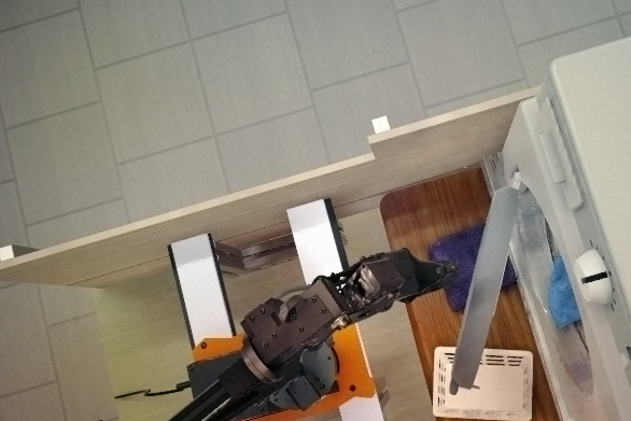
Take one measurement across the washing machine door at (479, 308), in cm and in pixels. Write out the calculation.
Actual span: about 23.4 cm
Opposite edges: (463, 388), (506, 186)
Span in the image = sqrt((506 - 463)^2 + (388 - 186)^2) = 207 px
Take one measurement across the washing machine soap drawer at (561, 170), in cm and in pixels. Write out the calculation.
Actual span: about 10.0 cm
Opposite edges: (541, 108), (574, 209)
Span in the image = sqrt((574 - 541)^2 + (209 - 108)^2) = 106 px
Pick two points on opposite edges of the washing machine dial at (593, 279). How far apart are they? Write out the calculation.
Actual span: about 4.6 cm
Opposite edges: (584, 253), (601, 303)
Span in the image = sqrt((601 - 584)^2 + (303 - 253)^2) = 53 px
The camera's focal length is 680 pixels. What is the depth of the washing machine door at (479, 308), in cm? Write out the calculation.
Distance = focal length * actual span / span in the image = 680 * 23.4 / 207 = 76.9 cm
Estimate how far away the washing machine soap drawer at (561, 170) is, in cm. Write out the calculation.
Distance = focal length * actual span / span in the image = 680 * 10.0 / 106 = 64.2 cm
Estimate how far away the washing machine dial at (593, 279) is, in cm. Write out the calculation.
Distance = focal length * actual span / span in the image = 680 * 4.6 / 53 = 59.0 cm
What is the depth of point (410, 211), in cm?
106.0
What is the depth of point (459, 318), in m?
1.036
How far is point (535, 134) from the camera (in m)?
0.676
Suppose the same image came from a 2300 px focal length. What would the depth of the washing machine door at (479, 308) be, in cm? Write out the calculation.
Distance = focal length * actual span / span in the image = 2300 * 23.4 / 207 = 260.0 cm
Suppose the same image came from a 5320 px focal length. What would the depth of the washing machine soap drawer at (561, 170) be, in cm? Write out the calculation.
Distance = focal length * actual span / span in the image = 5320 * 10.0 / 106 = 501.9 cm
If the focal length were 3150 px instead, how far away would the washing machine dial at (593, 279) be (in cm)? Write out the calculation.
Distance = focal length * actual span / span in the image = 3150 * 4.6 / 53 = 273.4 cm
